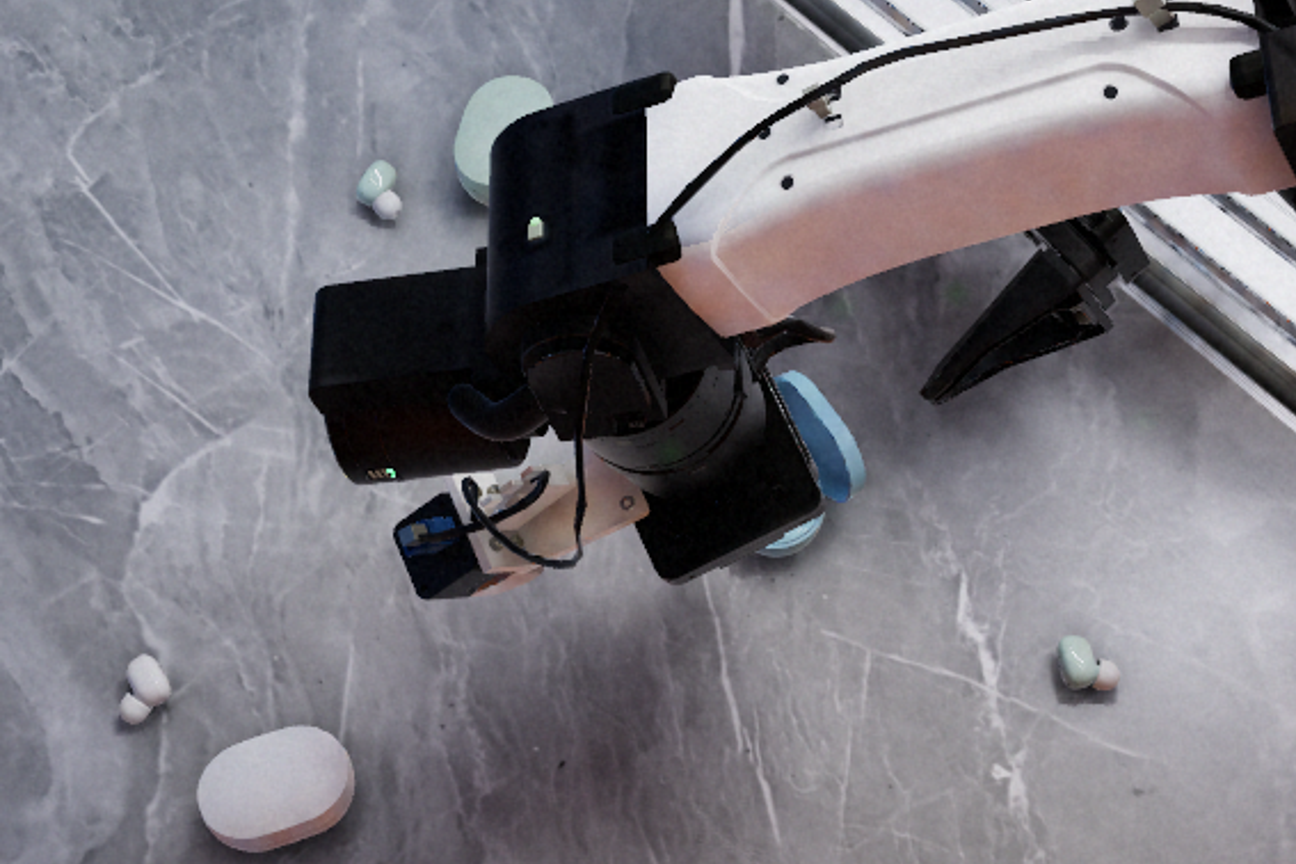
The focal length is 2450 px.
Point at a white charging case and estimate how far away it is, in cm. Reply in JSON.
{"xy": [302, 796], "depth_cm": 93.9}
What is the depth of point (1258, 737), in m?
0.964
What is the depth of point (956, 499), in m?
1.018
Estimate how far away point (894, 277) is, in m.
1.070
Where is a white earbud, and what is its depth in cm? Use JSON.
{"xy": [140, 668], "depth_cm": 98.1}
